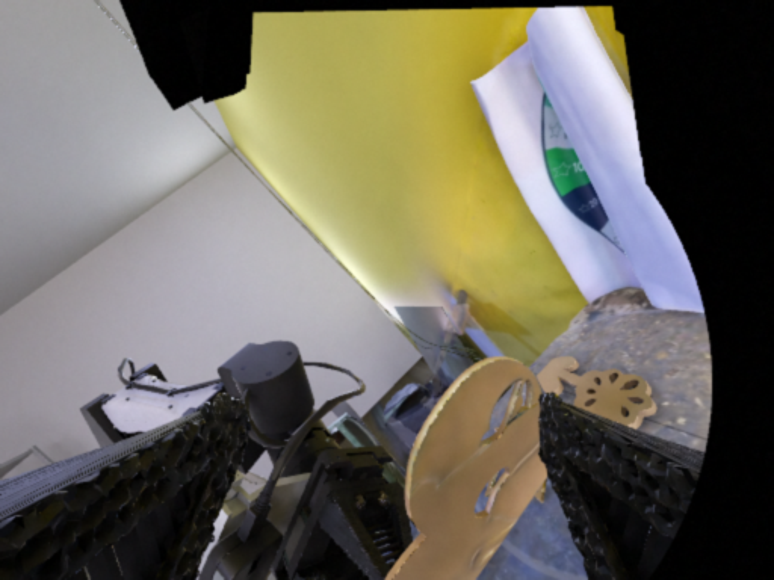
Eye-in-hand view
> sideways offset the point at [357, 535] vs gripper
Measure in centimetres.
2.0 cm left
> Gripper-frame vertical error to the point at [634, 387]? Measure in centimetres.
17.0 cm down
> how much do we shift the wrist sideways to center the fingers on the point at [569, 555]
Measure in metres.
0.175 m right
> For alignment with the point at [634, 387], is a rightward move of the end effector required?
yep
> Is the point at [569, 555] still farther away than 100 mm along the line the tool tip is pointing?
yep
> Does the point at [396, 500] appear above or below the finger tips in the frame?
below
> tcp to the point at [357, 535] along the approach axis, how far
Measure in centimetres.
approximately 6.1 cm
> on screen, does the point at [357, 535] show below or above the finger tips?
below
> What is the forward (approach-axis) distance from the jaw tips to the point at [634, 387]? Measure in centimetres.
approximately 26.6 cm
